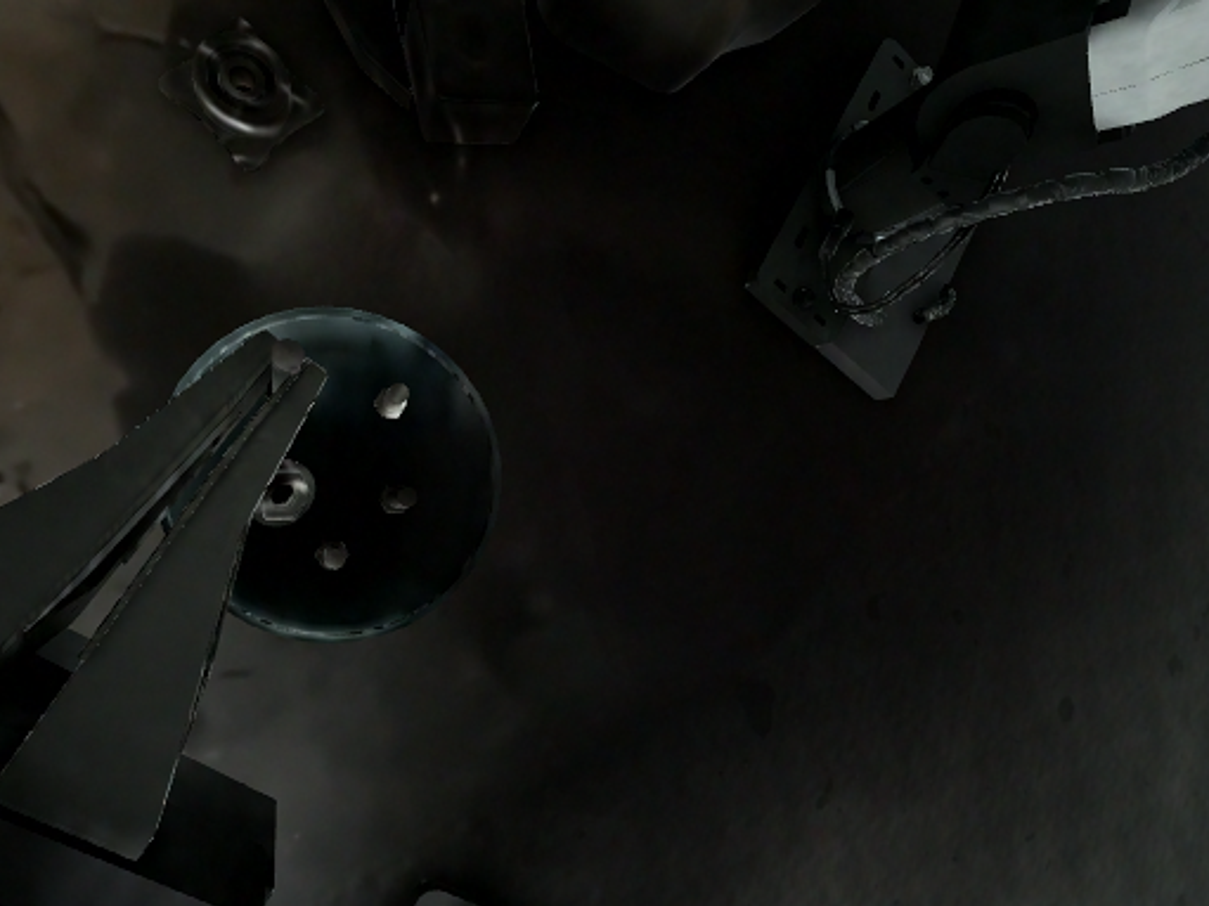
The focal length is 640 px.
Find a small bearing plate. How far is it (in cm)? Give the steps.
Position in the image: (244, 65)
Endpoints: (208, 127), (279, 56)
Size in the image = sqrt((279 - 208)^2 + (127 - 56)^2) = 100 px
Actual size: about 4.7 cm
Depth = focal length * actual size / size in the image = 640 * 4.7 / 100 = 30.1 cm
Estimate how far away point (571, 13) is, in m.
0.329
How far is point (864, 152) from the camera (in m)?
0.363
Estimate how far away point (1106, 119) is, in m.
0.276
